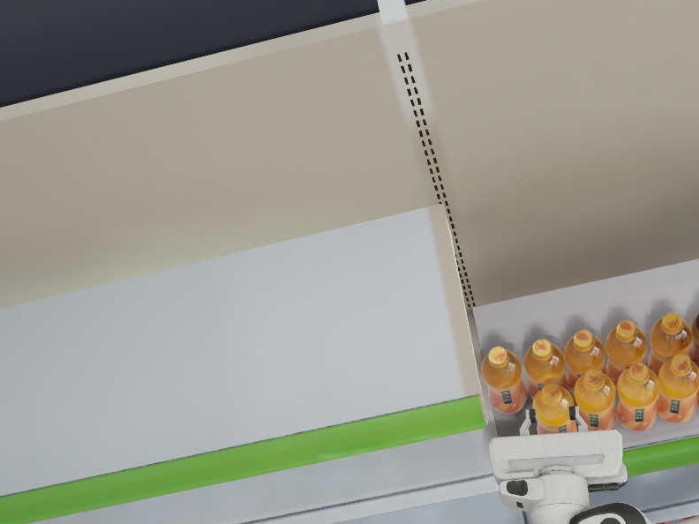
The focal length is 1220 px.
### Distance of the juice bottle at (642, 385) from camera < 460 centimetres? Write 1 for yes and 0 for no.
1

### How distant is the juice bottle at (642, 385) from the point at (551, 361)?
Looks like 15 centimetres.

### Tell me the distance from the camera to the point at (657, 389).
190 centimetres from the camera.

### What distance is the point at (552, 488) from the camera at?
Roughly 178 centimetres.

